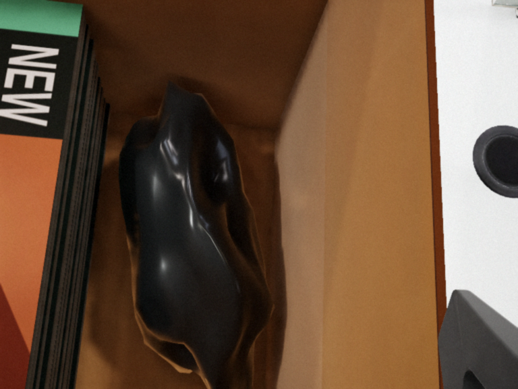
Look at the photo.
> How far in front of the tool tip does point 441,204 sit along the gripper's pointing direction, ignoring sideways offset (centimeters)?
8.8
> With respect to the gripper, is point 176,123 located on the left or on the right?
left
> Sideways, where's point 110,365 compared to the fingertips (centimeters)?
left: 12.3
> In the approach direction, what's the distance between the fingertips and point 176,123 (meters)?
0.313
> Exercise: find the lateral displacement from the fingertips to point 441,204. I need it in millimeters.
right: 69
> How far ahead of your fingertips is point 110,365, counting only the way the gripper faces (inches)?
10.1
